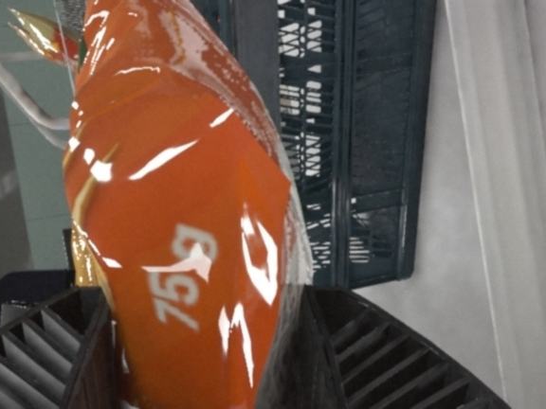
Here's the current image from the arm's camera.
How far forward along the gripper's pointing direction does the divider strip seen at (523, 184) sit relative to the gripper's fingertips in mm? Leave out the unit.
277
For the next grasp on the divider strip seen at (523, 184), shift left or shift right?
right
